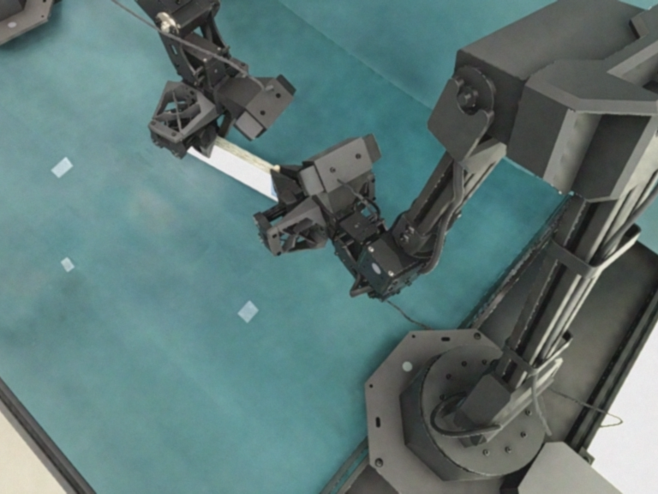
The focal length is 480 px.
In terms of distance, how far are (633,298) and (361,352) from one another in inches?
15.70

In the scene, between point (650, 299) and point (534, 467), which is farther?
point (650, 299)

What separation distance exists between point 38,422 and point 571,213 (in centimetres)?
56.3

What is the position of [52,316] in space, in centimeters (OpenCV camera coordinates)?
(-33.3, 8.4, 58.3)

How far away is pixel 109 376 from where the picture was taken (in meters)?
0.558

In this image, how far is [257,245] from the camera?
0.653 meters

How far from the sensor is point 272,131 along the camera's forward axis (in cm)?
74.7

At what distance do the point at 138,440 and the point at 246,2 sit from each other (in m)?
0.748

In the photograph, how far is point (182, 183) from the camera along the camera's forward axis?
2.255 feet

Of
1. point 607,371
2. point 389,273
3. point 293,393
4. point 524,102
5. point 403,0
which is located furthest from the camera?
point 403,0

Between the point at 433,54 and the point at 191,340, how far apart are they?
552 mm

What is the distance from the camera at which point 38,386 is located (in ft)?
1.789

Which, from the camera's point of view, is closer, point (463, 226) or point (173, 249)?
point (173, 249)

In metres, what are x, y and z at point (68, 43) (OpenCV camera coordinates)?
(-0.427, -0.333, 0.792)

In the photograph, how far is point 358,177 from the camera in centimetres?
47.4

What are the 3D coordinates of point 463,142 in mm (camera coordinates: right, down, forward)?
(65, -50, 234)

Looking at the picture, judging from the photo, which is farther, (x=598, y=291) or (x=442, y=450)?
(x=598, y=291)

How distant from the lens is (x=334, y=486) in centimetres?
51.7

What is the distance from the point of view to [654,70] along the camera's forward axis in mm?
210

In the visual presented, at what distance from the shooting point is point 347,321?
61.5cm

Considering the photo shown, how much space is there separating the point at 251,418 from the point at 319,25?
668 mm

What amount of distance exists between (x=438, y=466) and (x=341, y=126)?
0.506 meters

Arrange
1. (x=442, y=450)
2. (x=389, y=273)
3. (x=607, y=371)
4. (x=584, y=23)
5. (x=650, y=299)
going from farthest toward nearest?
(x=650, y=299)
(x=607, y=371)
(x=442, y=450)
(x=389, y=273)
(x=584, y=23)
